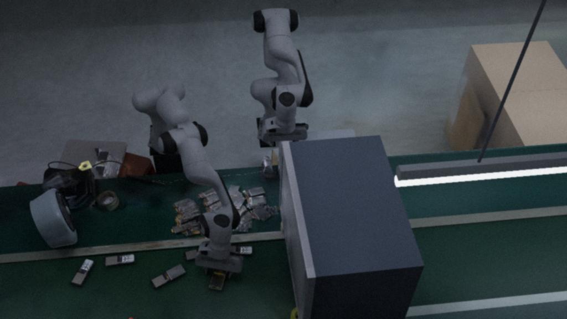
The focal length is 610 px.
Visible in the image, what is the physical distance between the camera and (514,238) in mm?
2813

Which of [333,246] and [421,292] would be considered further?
[421,292]

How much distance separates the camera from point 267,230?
9.164ft

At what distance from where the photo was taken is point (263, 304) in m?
2.55

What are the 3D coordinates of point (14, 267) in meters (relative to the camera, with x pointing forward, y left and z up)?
(2.629, 1.163, -0.465)

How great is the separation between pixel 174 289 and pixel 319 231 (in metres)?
0.74

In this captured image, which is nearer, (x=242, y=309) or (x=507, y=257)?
(x=242, y=309)

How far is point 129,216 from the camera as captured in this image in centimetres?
282.1

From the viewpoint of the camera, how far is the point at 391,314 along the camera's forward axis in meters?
2.39

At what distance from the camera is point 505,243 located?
2.79 meters

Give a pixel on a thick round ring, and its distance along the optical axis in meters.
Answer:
(101,195), 2.849 meters

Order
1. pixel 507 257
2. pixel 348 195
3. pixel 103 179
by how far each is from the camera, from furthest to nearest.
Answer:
pixel 103 179
pixel 507 257
pixel 348 195

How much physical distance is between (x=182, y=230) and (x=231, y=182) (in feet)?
1.20

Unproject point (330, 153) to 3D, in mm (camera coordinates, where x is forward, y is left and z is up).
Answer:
(2502, -194, 24)

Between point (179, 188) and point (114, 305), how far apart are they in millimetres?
657

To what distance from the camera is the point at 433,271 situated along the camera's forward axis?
2680 mm

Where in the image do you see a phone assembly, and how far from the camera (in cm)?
(118, 261), 265.4 cm

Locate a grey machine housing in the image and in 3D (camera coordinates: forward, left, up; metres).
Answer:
(329, 232), at (2.233, -0.168, -0.269)

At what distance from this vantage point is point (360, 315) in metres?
2.36

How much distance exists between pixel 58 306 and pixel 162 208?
624mm
